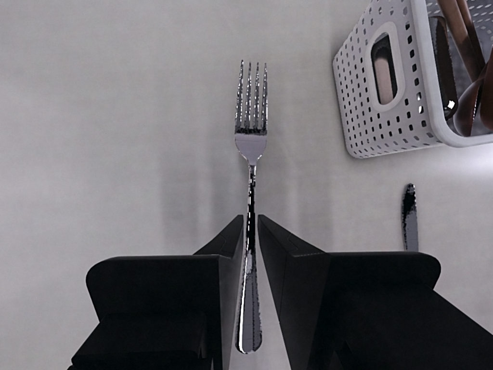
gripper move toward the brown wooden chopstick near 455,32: Right 0.173 m, then up 0.143 m, then forward 0.047 m.
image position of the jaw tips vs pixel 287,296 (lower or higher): Higher.
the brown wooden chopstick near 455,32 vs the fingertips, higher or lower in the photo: Higher.
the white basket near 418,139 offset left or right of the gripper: Right 0.218 m.
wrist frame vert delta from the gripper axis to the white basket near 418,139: Up 0.060 m.
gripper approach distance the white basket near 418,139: 0.086 m.
